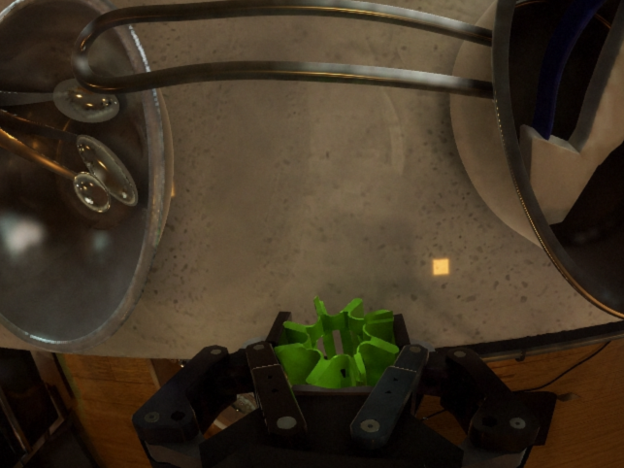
What is the separation between the fingertips and the metal utensil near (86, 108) in cm? A rough figure will do. Number only.
21

